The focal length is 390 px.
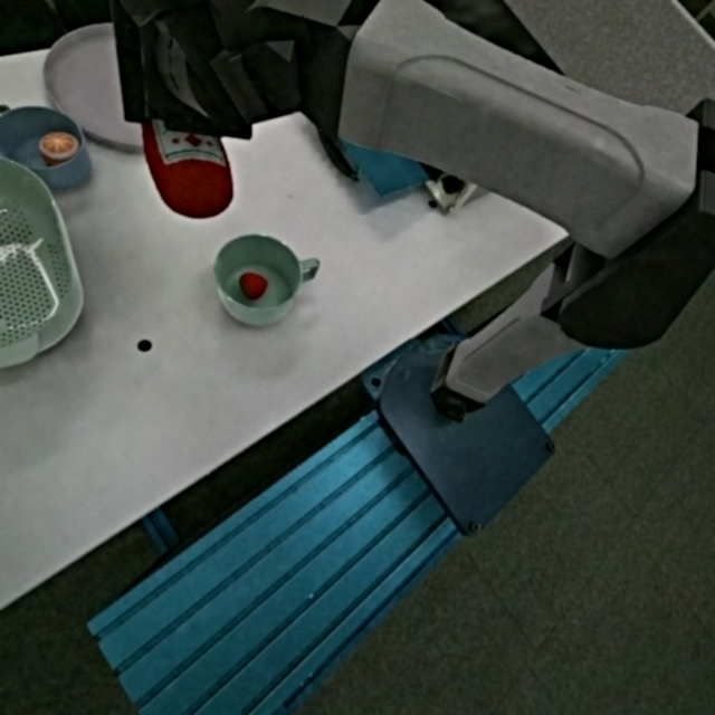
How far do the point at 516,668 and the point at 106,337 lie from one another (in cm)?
138.3

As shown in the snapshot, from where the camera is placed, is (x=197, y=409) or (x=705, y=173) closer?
(x=705, y=173)

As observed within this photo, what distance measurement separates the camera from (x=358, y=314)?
2.231 feet

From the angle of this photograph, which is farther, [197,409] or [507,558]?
[507,558]

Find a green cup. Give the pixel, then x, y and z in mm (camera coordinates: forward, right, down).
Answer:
(268,310), at (549, -126, -68)

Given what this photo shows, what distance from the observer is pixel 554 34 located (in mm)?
824

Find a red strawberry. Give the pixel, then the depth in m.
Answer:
(251, 287), 0.592 m

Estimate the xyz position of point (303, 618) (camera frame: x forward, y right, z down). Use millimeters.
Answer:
(519, -73, 351)

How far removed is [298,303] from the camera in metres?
0.655

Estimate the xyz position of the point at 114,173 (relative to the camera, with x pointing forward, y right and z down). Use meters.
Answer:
(0.632, -0.398, -0.301)

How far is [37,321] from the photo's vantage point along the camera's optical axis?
53.3 centimetres

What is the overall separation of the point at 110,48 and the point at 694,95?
1.073 metres

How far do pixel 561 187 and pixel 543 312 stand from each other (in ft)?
0.338

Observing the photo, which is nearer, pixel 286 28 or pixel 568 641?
pixel 286 28

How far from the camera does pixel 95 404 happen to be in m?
0.526

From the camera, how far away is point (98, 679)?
87.5 centimetres

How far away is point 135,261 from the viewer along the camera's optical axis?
1.965 ft

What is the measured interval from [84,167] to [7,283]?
0.208 meters

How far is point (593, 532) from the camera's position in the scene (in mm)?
1341
